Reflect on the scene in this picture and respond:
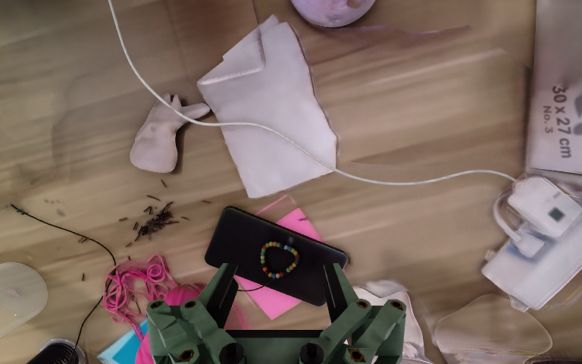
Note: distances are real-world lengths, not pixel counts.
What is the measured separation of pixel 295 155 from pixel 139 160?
0.563ft

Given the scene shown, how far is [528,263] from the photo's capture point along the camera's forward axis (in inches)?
10.07

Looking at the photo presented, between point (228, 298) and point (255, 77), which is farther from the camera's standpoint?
point (255, 77)

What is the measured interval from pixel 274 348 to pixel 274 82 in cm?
24.0

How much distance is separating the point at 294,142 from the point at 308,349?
0.660 feet

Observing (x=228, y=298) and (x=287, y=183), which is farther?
(x=287, y=183)

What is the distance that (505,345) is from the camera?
1.002 ft

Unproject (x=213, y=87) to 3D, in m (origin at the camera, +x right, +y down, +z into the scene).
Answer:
(-0.087, -0.106, 0.256)

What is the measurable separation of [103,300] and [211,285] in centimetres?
24.7

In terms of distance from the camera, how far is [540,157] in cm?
25.6

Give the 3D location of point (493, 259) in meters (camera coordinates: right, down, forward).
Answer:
(0.253, 0.097, 0.285)

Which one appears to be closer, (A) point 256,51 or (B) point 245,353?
(B) point 245,353

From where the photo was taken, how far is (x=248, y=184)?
0.895ft

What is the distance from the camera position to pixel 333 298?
145 mm

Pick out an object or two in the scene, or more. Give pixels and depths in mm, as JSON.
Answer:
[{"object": "white charger", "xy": [540, 203], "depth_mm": 245}, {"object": "small dark tubes", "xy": [157, 221], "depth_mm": 279}, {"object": "white folded sheet", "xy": [269, 57], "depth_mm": 251}, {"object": "white glove", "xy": [148, 153], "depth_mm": 249}, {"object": "pink yarn ball", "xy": [179, 297], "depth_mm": 261}, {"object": "pink paper sheet", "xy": [273, 300], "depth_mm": 298}]

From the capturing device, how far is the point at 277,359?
102 millimetres

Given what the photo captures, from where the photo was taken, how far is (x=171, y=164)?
262 mm

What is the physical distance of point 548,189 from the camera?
0.246m
